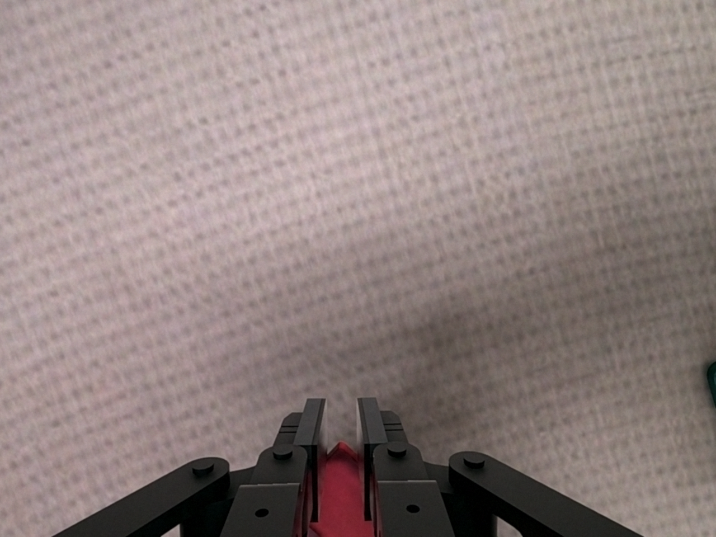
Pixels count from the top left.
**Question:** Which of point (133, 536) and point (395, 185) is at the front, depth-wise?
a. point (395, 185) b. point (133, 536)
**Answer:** b

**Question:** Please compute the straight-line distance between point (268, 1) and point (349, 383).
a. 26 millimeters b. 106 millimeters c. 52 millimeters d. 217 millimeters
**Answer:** d

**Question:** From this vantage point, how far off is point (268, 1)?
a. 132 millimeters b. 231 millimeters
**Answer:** b

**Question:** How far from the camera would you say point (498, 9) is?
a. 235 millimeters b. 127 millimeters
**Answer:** a

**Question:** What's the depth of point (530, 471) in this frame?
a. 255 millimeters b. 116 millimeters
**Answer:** a

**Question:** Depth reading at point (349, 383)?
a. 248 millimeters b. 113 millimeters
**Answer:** a

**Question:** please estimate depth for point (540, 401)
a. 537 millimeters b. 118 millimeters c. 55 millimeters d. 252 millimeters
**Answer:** d

